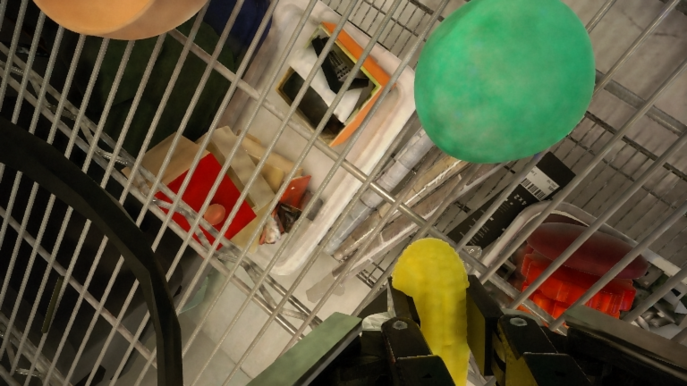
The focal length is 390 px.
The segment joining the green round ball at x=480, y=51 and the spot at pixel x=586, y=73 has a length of 3.8 centimeters.
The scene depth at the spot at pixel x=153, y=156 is 51.7 centimeters.
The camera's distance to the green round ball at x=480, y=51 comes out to 13.1 centimeters.
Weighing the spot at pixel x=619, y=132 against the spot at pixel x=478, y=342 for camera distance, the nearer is the spot at pixel x=478, y=342.
